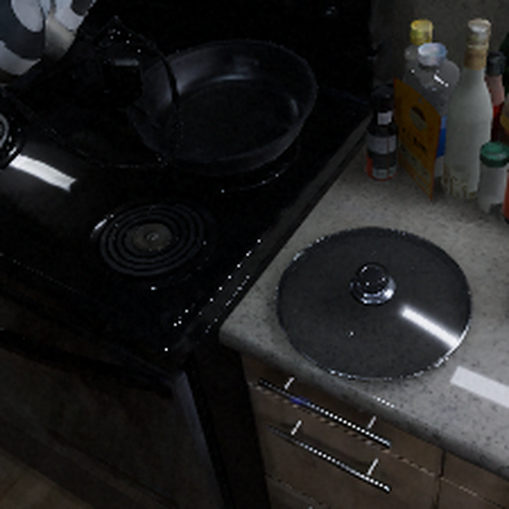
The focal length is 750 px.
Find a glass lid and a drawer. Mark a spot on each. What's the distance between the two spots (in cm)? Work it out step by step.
Glass lid: pixel (365, 274), depth ≈ 99.0 cm
Drawer: pixel (387, 487), depth ≈ 105.2 cm
Gap across the image ≈ 30.5 cm
Depth gap = 105.2 - 99.0 = 6.2 cm
Straight-line distance = √(gap across the image² + depth gap²) = √(30.5² + 6.2²) = 31.1 cm
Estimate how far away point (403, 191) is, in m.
1.19
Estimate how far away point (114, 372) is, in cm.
100.2
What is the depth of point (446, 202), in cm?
115.9
